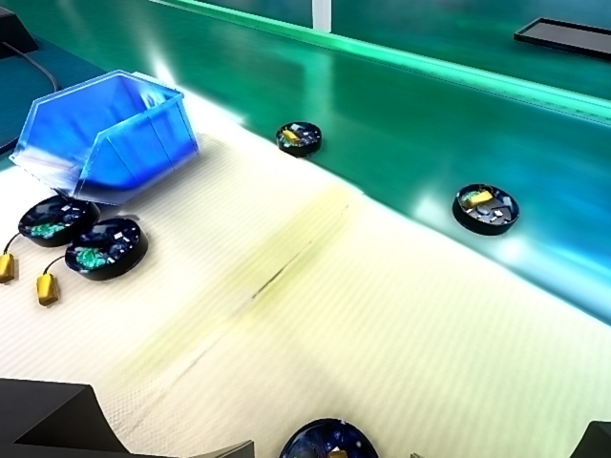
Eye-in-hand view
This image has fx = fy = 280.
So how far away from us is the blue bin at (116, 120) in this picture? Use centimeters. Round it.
36 cm.

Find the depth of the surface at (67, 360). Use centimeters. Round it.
20 cm.

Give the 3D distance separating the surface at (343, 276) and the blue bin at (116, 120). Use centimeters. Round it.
34 cm.

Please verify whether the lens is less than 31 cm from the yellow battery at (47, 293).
Yes.

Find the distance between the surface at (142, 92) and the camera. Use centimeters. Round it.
34 cm.

